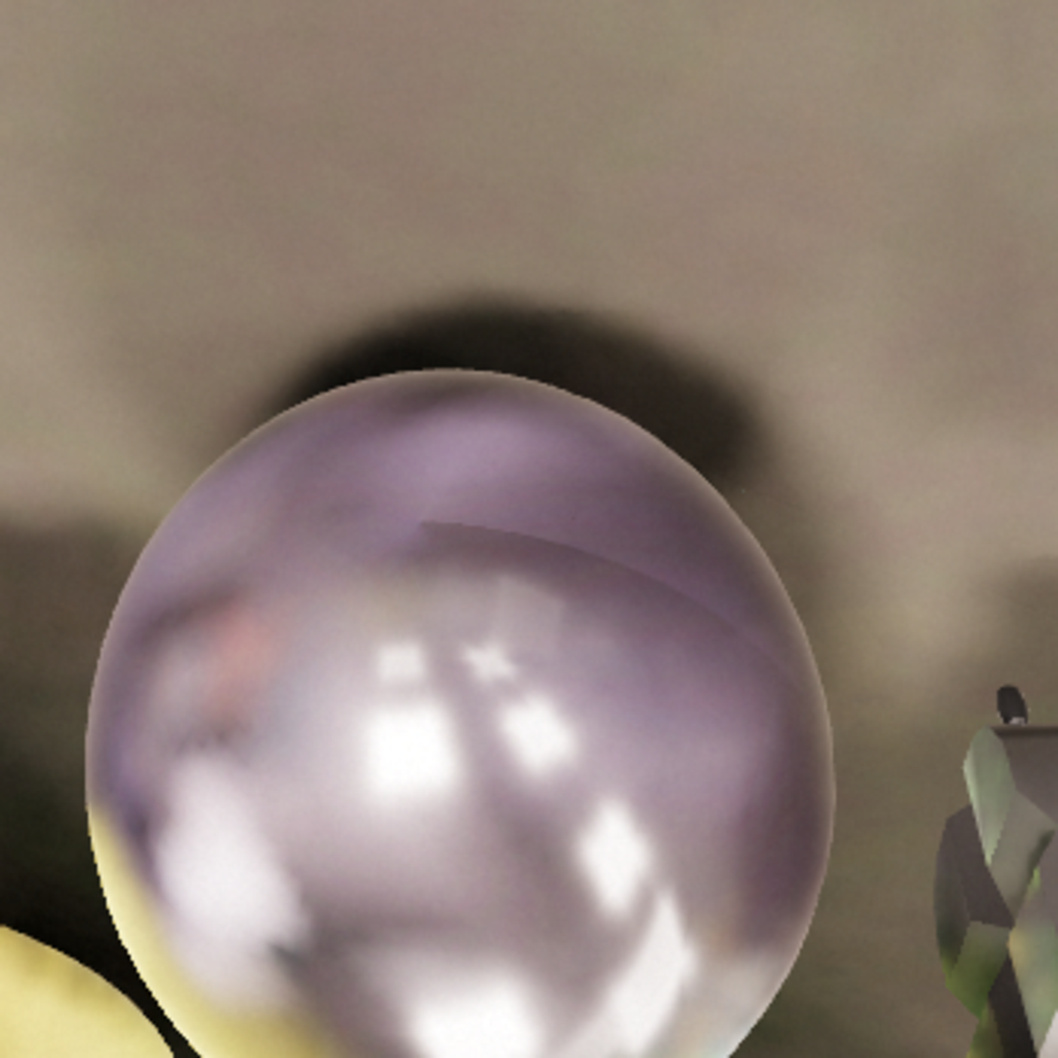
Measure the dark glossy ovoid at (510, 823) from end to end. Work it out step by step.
Real span ≈ 3.9 cm
Endpoints: (182, 495), (735, 1048)
Span in the image = sqrt((735 - 182)^2 + (1048 - 495)^2) = 782 px
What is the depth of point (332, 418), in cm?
11.2
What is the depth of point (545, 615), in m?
0.103
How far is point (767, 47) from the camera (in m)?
0.110
